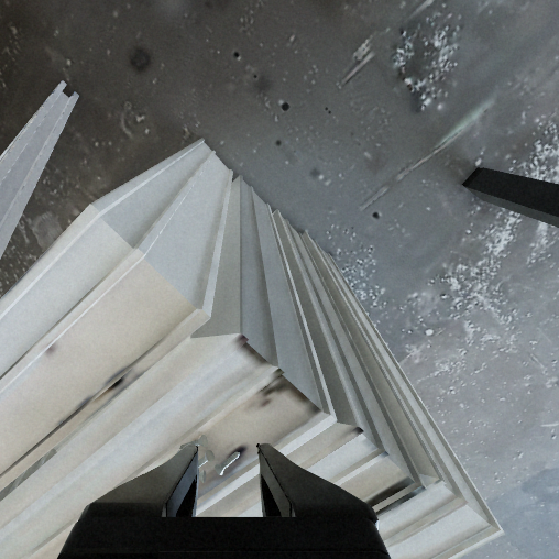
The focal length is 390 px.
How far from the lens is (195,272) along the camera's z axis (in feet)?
0.830

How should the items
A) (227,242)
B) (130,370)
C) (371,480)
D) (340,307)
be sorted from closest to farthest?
(130,370) < (371,480) < (227,242) < (340,307)

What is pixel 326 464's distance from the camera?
270 millimetres

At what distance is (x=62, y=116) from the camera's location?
554 millimetres

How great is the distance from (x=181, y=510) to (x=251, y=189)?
659mm

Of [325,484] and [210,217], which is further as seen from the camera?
[210,217]

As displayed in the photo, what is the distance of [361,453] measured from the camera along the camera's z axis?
0.879ft

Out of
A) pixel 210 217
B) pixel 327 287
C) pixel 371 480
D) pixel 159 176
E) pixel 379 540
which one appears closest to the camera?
pixel 379 540

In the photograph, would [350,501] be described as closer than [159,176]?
Yes

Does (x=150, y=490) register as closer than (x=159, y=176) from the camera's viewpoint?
Yes

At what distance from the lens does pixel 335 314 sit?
498 millimetres

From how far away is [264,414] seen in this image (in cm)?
24.8

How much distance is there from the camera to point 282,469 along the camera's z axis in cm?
12.5

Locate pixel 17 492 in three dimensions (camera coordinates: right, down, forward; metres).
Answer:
(-0.220, 0.179, 0.306)

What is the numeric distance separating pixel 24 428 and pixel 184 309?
0.141 metres

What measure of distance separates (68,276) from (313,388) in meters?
0.167

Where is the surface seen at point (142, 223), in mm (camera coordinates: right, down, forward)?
(-85, -34, 233)

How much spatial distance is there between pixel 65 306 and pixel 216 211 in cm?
23.7

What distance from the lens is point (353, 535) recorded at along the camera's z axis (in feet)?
0.280

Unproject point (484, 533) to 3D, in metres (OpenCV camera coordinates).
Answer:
(0.146, 0.183, 0.308)

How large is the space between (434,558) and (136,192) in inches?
13.78

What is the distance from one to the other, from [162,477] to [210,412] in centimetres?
13.4

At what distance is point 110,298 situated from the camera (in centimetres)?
21.1
